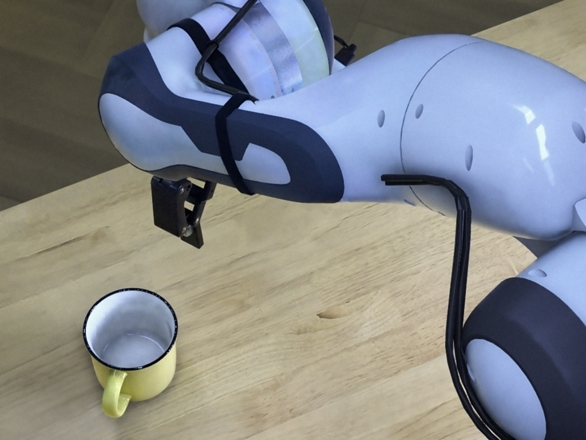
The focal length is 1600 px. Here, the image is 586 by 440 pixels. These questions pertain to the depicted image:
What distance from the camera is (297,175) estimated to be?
101.1 cm

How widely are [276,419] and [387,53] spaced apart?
29.27 inches

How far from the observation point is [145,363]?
1.688 metres

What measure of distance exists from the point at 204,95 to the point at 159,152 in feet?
0.209

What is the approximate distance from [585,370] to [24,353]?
3.185 feet

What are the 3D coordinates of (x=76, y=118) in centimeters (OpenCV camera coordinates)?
(-36.8, -17.2, 273.5)

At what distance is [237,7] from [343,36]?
1699 mm

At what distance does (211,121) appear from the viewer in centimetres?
105.5

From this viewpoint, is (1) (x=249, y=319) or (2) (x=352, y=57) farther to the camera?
(1) (x=249, y=319)

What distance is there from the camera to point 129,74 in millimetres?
1120

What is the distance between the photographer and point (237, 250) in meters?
1.781

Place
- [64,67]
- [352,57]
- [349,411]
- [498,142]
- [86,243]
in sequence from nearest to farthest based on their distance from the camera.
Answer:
[498,142], [352,57], [349,411], [86,243], [64,67]

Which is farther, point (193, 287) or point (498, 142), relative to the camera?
point (193, 287)

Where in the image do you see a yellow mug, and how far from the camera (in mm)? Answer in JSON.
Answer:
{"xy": [137, 325], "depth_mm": 1701}

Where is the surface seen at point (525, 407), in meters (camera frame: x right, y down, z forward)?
(0.124, 0.100, 0.858)

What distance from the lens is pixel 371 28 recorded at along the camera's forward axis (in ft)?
9.358

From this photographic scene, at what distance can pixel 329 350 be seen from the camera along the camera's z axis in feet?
5.622

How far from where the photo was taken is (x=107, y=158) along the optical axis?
105.96 inches
